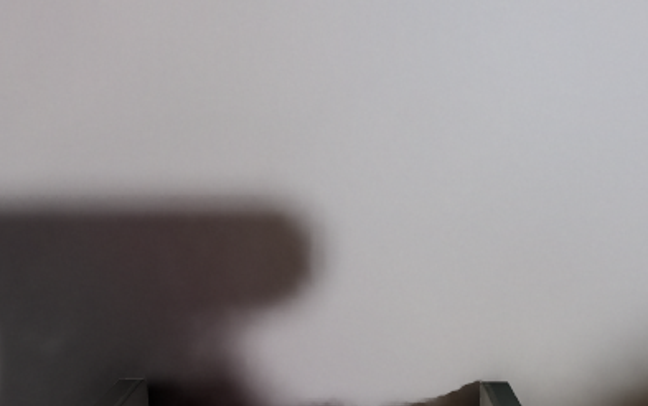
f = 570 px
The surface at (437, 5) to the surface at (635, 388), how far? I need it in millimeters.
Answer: Approximately 107 mm
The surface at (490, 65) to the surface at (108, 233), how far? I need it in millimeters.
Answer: Approximately 100 mm
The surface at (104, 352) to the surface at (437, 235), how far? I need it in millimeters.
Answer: Approximately 91 mm
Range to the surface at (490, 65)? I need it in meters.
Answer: Approximately 0.13 m
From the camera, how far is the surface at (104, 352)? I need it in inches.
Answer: Approximately 6 in
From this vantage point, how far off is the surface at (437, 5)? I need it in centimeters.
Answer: Approximately 13 cm
